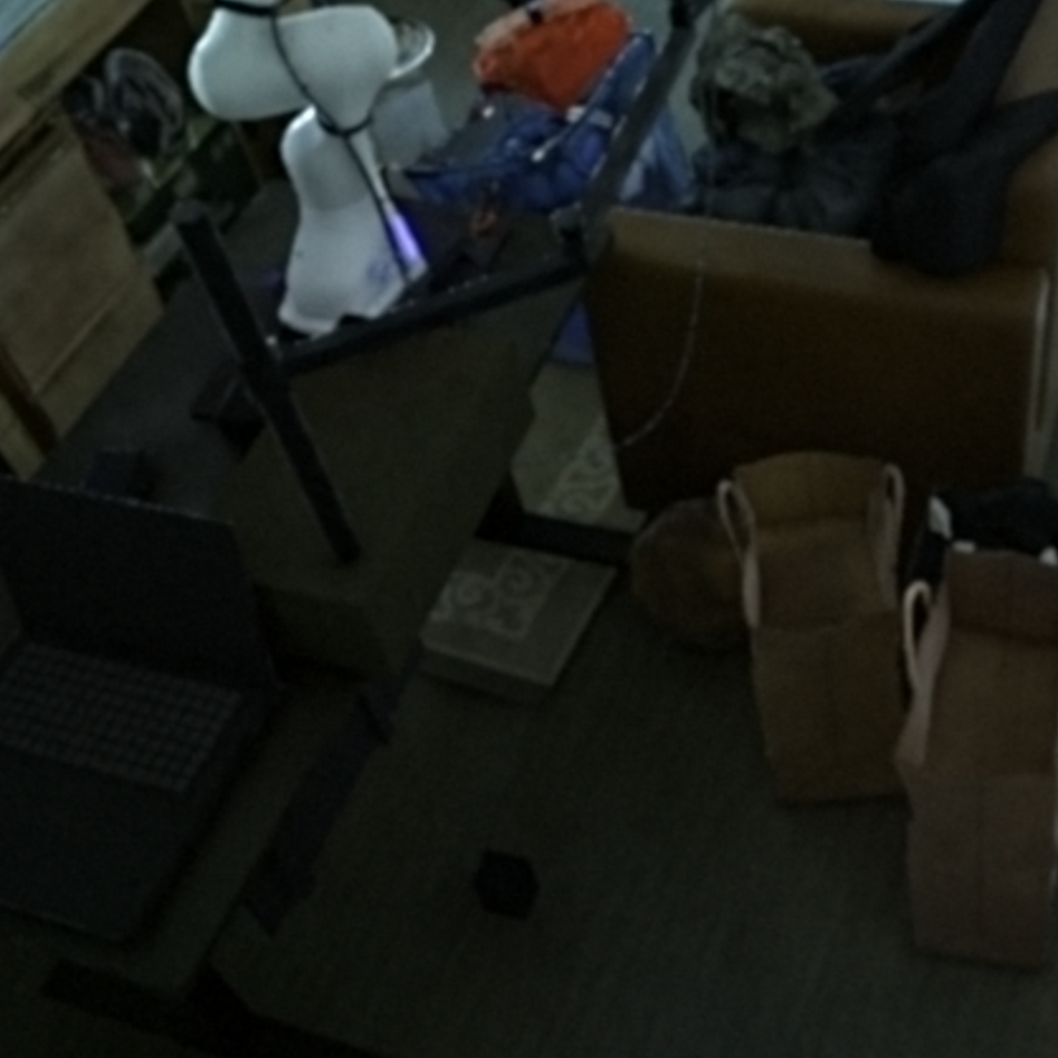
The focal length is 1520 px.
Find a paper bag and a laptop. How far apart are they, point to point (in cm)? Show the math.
Paper bag: pixel (973, 679), depth ~ 202.8 cm
Laptop: pixel (120, 768), depth ~ 166.8 cm
Difference in the image plane ~ 100.6 cm
Depth difference = 202.8 - 166.8 = 36.0 cm
Distance = sqrt(difference in the image plane**2 + depth difference**2) = sqrt(100.6**2 + 36.0**2) = 106.8 cm
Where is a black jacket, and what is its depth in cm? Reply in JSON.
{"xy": [958, 186], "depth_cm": 198.7}
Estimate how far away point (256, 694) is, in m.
1.712
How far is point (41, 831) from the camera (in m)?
1.628
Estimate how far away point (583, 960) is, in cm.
222.6
